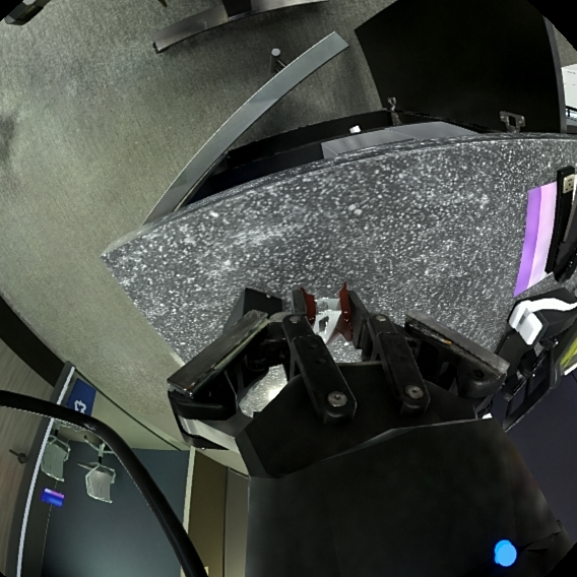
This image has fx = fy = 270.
Relative to the camera, pixel x=83, y=266 sits at a depth of 1172mm.
A straight line from the black stapler at x=568, y=253 to the cabinet door at x=442, y=49 would be 440mm long.
The estimated depth of the black stapler at x=568, y=253 from the camera is 218mm.
In camera coordinates, the cabinet door at x=442, y=49 has a depth of 317mm.
Of pixel x=372, y=268 and pixel x=292, y=11, the shallower in depth is pixel x=372, y=268.
The distance from the camera to pixel x=456, y=323 is 333mm.
